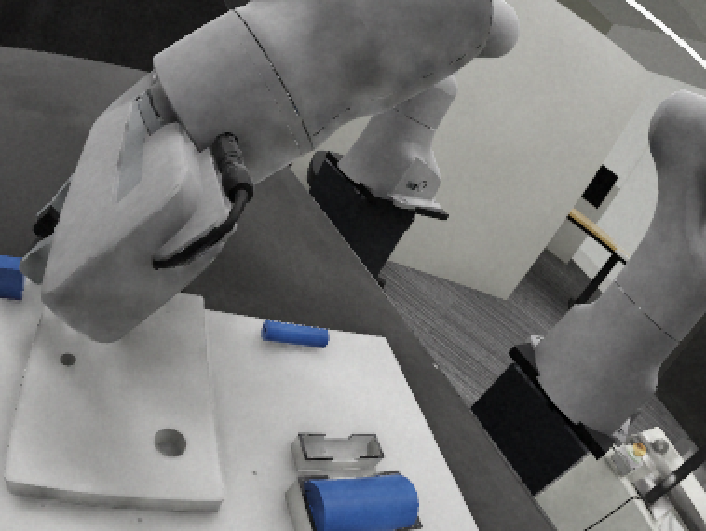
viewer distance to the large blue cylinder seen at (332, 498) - 7.1 inches
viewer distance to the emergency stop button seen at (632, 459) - 31.1 inches
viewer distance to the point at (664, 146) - 14.2 inches
